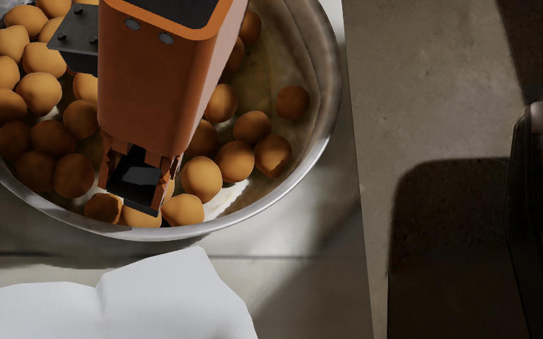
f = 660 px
Please tell me the depth of the orange-brown ball at <32, 163> as seen from the camera. Use m. No need to be exact. Return JSON.

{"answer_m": 0.44}

In this picture, how far from the camera is the silver metal bowl at <331, 97>? Use m. No need to be exact. Return JSON.

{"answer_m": 0.48}

How much depth separates the surface at <187, 97> from the surface at <254, 195>? Use m. No need to be exact. Return JSON.

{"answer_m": 0.25}

What's the depth of the surface at <146, 286> in this frame? Use m. No need to be exact. Return JSON.

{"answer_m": 0.39}

The surface at <229, 73> to the silver metal bowl at <331, 97>, how far? Use m. No need to be exact. Return JSON.

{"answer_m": 0.09}

